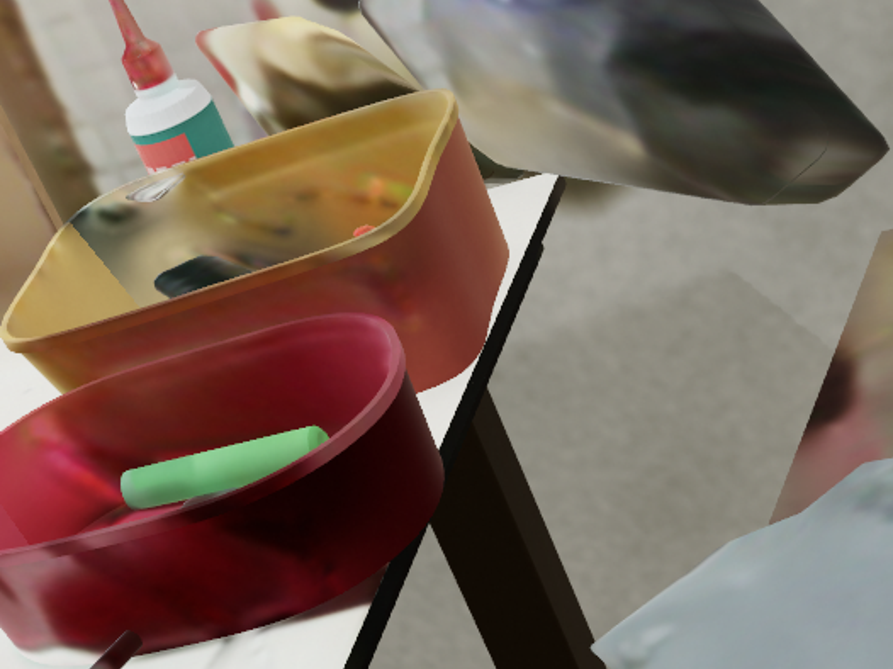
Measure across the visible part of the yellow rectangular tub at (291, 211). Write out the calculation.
True span ≈ 19.8 cm
Edges: (29, 363), (497, 216)
Span in the image = √((497 - 29)² + (363 - 216)²) = 491 px
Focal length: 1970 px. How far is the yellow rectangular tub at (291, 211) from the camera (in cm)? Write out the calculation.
Depth = focal length · true span / span in the image = 1970 · 19.8 / 491 = 79.4 cm
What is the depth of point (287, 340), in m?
0.736
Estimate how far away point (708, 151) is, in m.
0.834
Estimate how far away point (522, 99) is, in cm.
85.6
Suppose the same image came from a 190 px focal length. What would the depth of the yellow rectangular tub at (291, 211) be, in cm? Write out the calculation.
Depth = focal length · true span / span in the image = 190 · 19.8 / 491 = 7.7 cm
